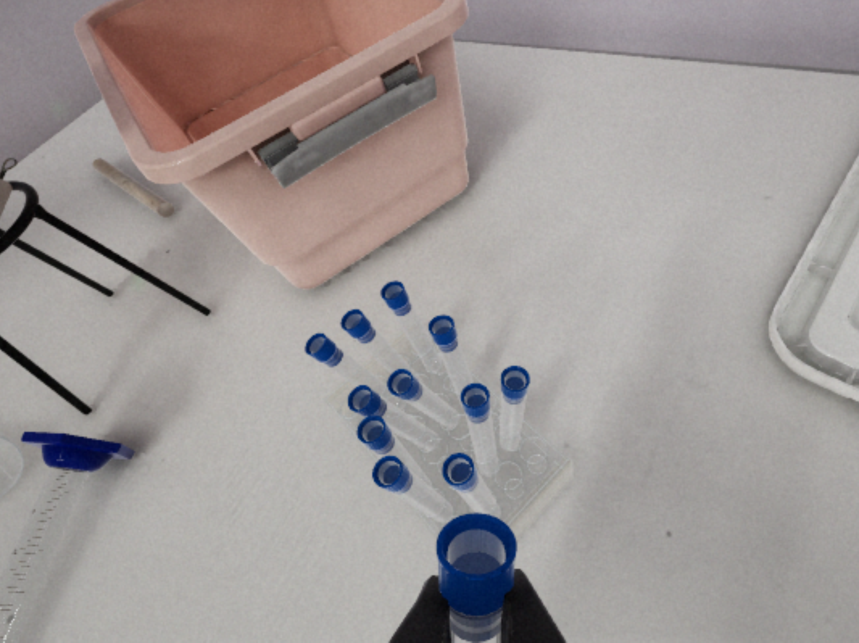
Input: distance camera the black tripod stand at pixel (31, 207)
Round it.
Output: The camera is 28 centimetres from the black tripod stand at pixel (31, 207).
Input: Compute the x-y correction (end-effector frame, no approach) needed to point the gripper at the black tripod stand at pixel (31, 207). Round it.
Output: Approximately 26 centimetres to the left and 8 centimetres up.
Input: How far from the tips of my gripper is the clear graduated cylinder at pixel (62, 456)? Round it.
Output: approx 32 centimetres
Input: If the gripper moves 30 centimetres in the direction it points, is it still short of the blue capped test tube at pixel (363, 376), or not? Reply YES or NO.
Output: NO
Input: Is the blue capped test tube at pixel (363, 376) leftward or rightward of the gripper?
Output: It's left for the blue capped test tube at pixel (363, 376).
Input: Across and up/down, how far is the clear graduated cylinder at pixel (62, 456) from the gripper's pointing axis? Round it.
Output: To center the clear graduated cylinder at pixel (62, 456) on the tool axis, the gripper moves 25 centimetres to the left and 7 centimetres down.
